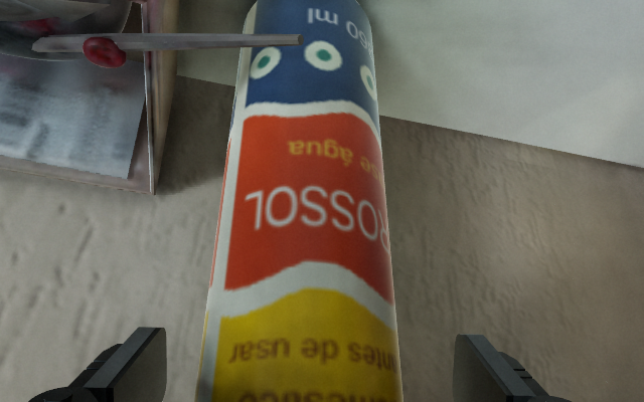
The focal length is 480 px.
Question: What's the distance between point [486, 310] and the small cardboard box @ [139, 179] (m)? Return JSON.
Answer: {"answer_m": 0.167}

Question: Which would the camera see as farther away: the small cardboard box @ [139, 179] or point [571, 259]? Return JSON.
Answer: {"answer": "point [571, 259]"}

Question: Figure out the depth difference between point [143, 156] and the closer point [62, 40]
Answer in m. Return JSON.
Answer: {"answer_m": 0.062}

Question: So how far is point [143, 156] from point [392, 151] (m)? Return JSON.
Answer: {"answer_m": 0.128}

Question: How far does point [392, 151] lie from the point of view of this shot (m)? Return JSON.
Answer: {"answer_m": 0.263}

